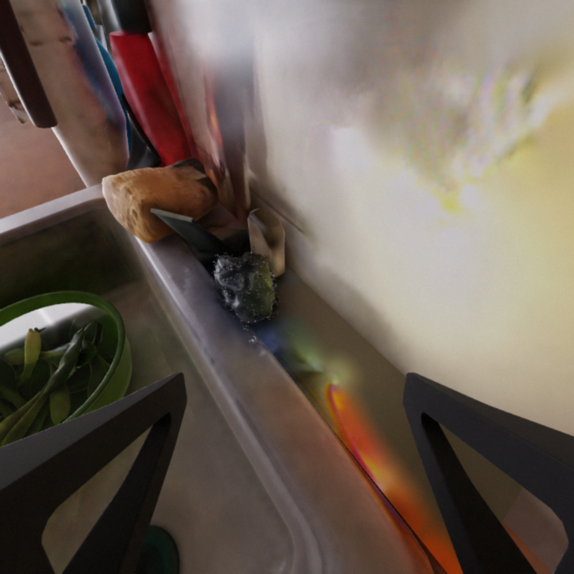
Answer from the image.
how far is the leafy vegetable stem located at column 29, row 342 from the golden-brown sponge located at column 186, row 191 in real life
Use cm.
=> 22.4 cm.
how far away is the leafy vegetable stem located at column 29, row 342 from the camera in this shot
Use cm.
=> 29.2 cm.
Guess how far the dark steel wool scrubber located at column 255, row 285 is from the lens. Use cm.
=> 21.6 cm.
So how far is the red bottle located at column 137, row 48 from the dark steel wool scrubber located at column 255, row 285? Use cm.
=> 27.3 cm.
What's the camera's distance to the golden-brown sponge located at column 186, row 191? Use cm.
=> 27.8 cm.
